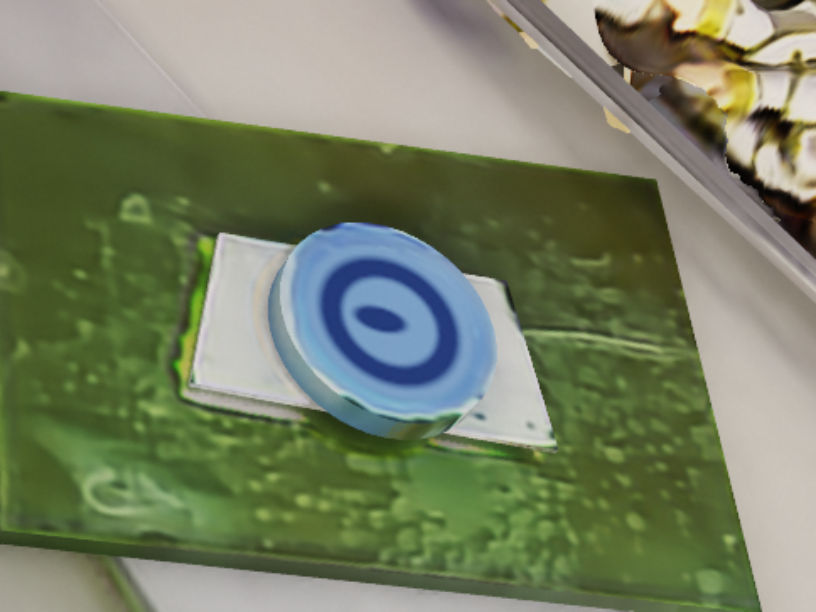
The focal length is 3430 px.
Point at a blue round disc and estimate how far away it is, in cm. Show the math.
Location: (427, 336)
Edge pixels: (286, 259), (477, 402)
Size in pixels = sqrt((477 - 286)^2 + (402 - 259)^2) = 239 px
Physical size ≈ 2.9 cm
Distance from the camera = focal length * physical size / size in pixels = 3430 * 2.9 / 239 = 41.6 cm
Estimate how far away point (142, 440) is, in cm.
39.6
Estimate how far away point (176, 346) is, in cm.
40.7
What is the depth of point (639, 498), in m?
0.43
